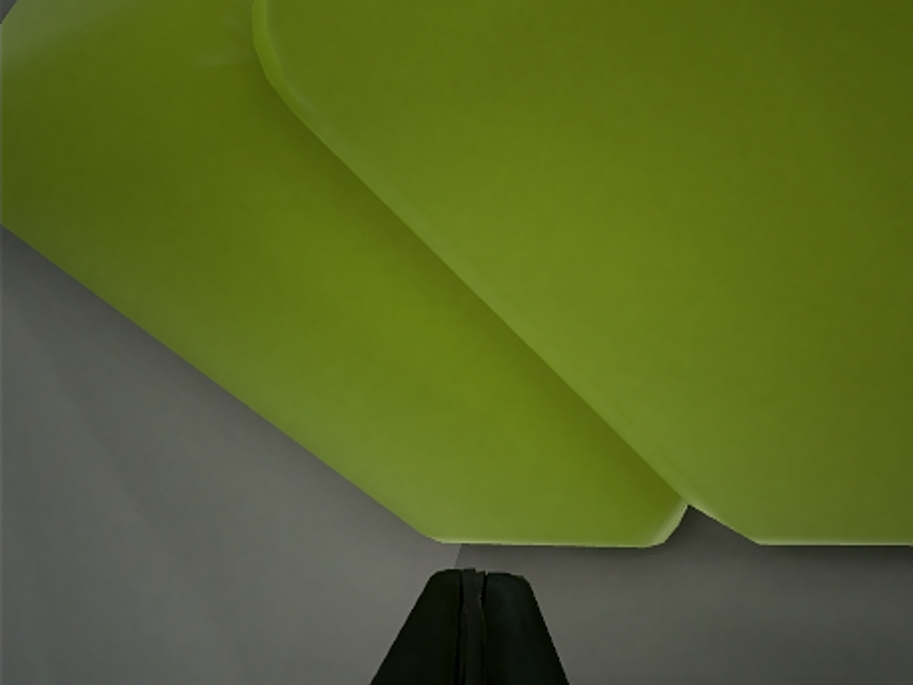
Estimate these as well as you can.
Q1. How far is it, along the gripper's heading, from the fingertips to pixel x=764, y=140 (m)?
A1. Still 0.036 meters.

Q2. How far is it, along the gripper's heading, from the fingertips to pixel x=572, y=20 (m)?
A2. Still 0.036 meters.

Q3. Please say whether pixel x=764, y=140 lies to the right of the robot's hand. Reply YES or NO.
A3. YES

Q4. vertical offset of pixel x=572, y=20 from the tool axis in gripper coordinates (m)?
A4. Shift 0.036 meters up.

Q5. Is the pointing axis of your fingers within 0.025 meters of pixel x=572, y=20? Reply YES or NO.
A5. NO

